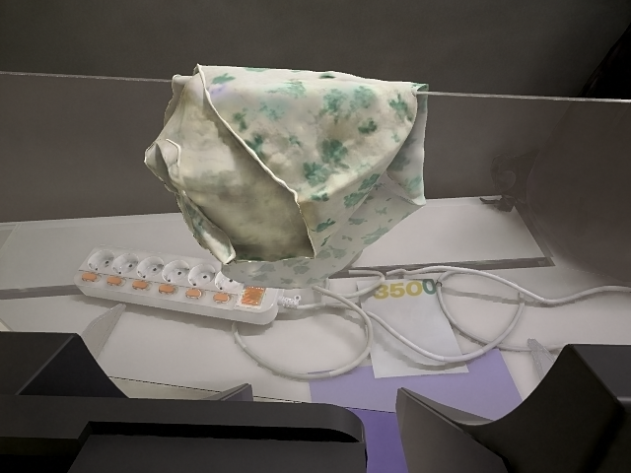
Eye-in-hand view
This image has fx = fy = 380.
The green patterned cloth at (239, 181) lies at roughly 20.4 centimeters from the camera.
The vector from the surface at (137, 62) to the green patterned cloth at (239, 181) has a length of 45.5 centimeters.
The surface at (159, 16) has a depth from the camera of 50.1 centimeters.
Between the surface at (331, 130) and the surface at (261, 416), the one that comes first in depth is the surface at (261, 416).
